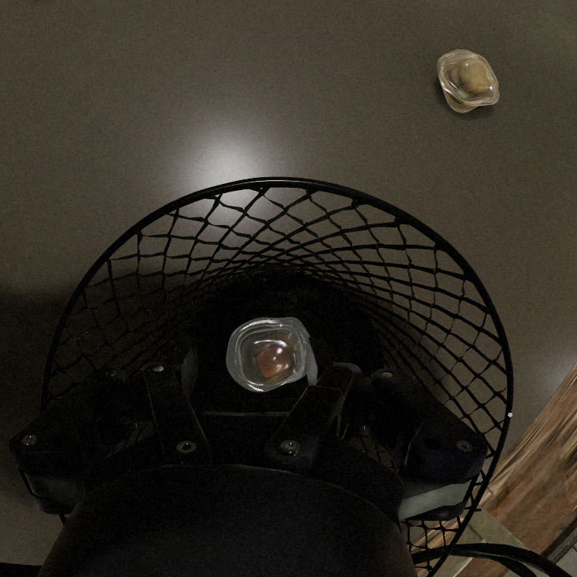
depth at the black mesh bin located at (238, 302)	20 cm
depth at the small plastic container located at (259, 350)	17 cm
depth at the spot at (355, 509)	5 cm
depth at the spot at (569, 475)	121 cm
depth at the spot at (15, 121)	19 cm
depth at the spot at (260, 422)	10 cm
